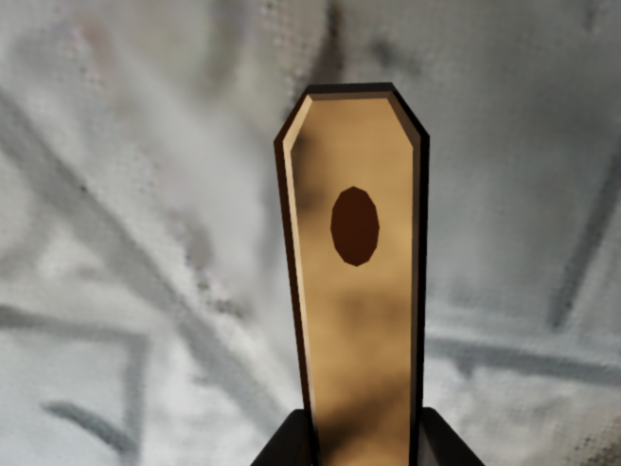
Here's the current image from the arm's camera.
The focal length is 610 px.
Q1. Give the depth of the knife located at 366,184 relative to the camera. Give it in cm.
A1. approximately 8.2 centimetres

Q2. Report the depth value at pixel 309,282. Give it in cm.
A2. approximately 8.9 centimetres

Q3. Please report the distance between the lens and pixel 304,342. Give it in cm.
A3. approximately 9.9 centimetres

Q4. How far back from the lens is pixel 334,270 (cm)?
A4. approximately 8.8 centimetres

